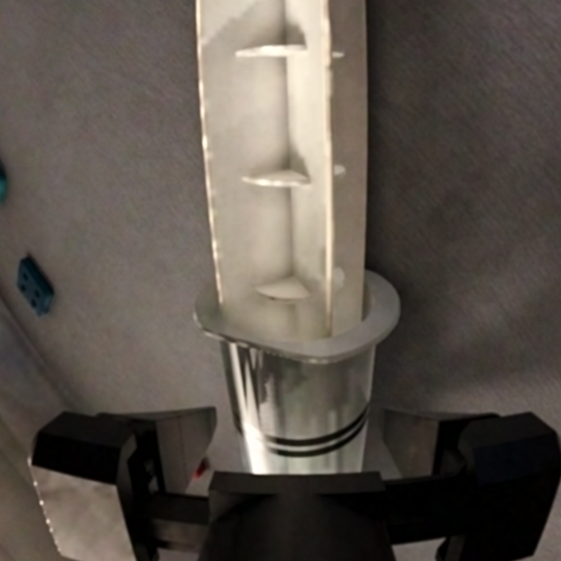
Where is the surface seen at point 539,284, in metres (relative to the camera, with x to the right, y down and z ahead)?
(0.115, 0.005, 0.151)

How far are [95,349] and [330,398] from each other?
0.872 ft

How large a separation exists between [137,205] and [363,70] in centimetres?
16.3

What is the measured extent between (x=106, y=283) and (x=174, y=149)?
0.432 feet

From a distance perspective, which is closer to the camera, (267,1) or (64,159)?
(267,1)

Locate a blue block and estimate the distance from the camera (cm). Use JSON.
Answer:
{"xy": [31, 289], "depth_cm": 33.3}

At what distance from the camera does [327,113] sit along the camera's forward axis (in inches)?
4.09

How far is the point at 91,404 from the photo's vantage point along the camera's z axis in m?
0.396

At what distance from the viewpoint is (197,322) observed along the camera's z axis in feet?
0.494

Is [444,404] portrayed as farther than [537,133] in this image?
Yes

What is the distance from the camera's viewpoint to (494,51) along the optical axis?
0.395 ft

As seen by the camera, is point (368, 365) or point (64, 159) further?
point (64, 159)

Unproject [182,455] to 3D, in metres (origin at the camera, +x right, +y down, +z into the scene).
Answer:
(-0.042, 0.075, 0.156)

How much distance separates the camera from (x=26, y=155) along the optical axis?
0.901 ft

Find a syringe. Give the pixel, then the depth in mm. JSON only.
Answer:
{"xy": [279, 359], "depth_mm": 138}

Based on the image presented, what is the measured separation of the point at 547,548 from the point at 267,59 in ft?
1.235

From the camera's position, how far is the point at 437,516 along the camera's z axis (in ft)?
0.358

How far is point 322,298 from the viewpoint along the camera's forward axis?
135 mm

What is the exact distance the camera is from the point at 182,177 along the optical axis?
0.211 metres
